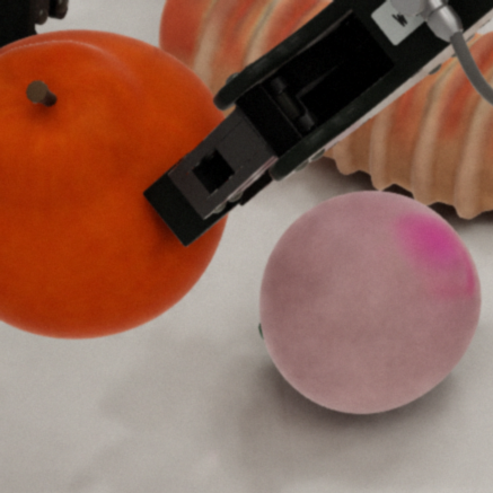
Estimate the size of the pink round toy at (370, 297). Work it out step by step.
True size ≈ 6.6 cm
Endpoints: (287, 381), (447, 222)
Apparent size = √((447 - 287)² + (381 - 222)²) = 226 px
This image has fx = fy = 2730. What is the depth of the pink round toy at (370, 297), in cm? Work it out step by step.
Distance from the camera = focal length × true size / apparent size = 2730 × 6.6 / 226 = 79.7 cm
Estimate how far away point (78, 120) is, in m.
0.70
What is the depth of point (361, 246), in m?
0.78
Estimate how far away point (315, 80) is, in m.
0.66
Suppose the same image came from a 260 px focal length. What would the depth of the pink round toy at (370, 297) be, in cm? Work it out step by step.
Distance from the camera = focal length × true size / apparent size = 260 × 6.6 / 226 = 7.6 cm
